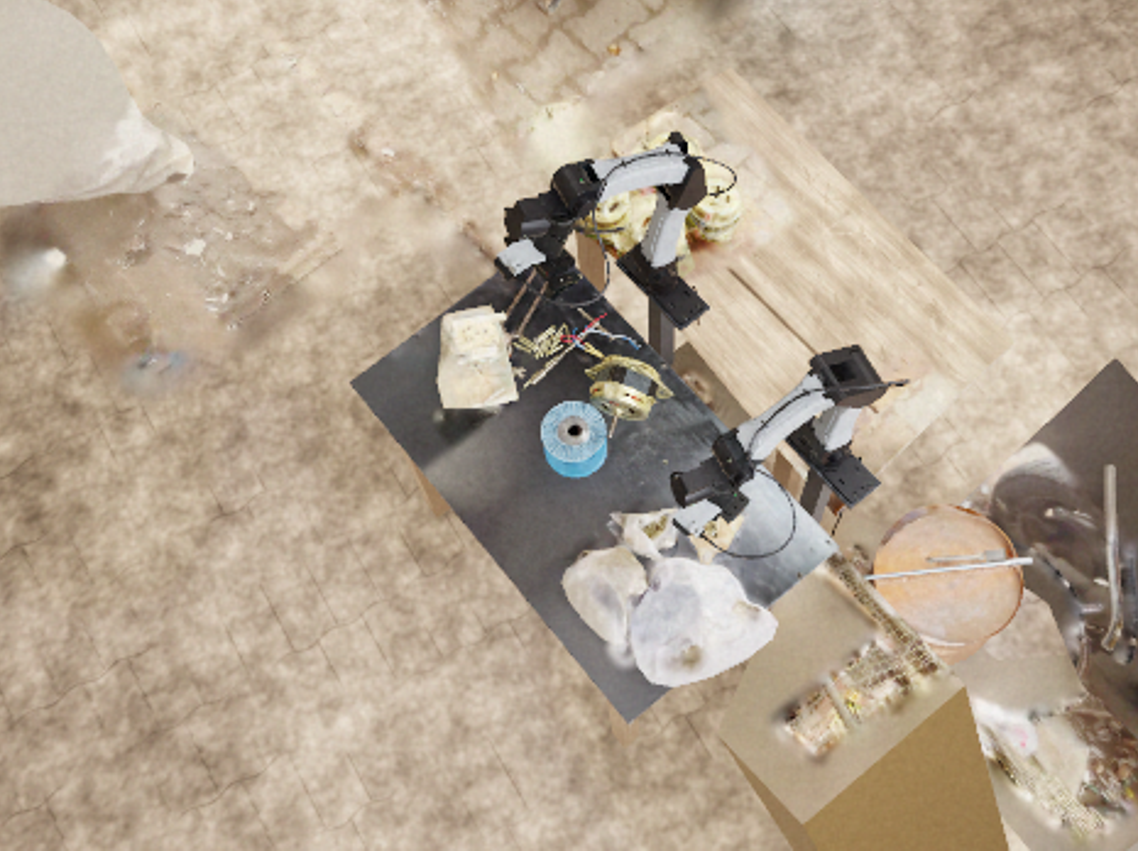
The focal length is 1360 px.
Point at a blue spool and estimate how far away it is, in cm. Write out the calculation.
Position in the image: (586, 436)
Endpoints: (573, 401), (573, 476)
Size in pixels = 476 − 401 = 75 px
True size ≈ 15.4 cm
Depth = focal length × true size ÷ size in pixels = 1360 × 15.4 ÷ 75 = 279.3 cm
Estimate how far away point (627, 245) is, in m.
3.121
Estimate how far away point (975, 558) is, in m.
2.877
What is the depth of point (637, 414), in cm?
265.0
